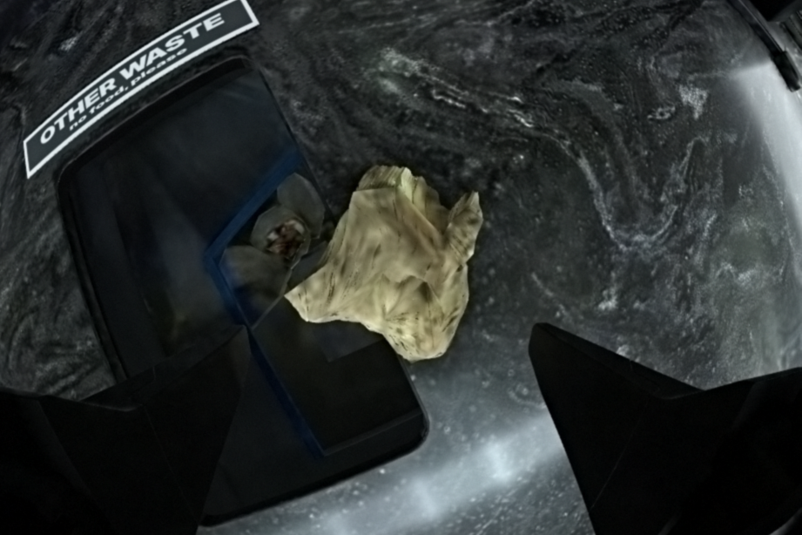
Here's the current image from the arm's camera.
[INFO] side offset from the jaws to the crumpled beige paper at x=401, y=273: right 0.6 centimetres
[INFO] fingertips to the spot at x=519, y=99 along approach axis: 11.0 centimetres
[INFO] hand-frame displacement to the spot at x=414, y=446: right 1.7 centimetres, down 8.1 centimetres, forward 3.7 centimetres
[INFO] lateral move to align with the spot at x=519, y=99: right 7.5 centimetres
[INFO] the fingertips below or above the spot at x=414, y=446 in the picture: above
